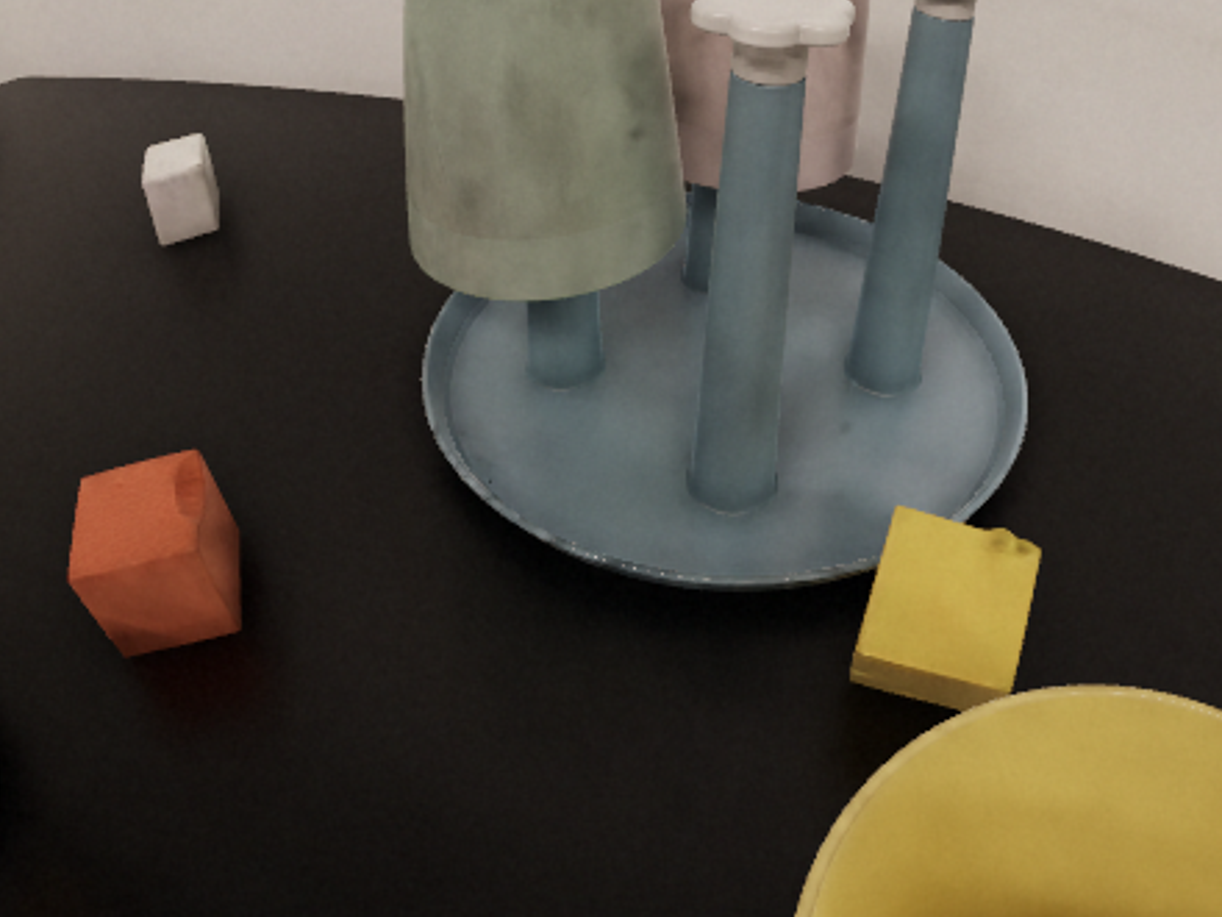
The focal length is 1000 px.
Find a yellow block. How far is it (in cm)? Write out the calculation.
Pixel: (942, 612)
Opposite edges: (872, 591), (1024, 630)
Size in pixels = sqrt((1024 - 872)**2 + (630 - 591)**2) = 157 px
Actual size ~ 3.3 cm
Depth = focal length * actual size / size in pixels = 1000 * 3.3 / 157 = 21.0 cm
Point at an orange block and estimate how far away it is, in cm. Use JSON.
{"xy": [140, 551], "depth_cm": 20.2}
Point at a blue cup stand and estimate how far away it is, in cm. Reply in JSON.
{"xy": [837, 326], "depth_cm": 32.1}
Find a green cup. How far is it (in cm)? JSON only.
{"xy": [517, 170], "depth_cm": 20.8}
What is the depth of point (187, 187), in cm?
32.5
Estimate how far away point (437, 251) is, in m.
0.229
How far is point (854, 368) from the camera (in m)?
0.301
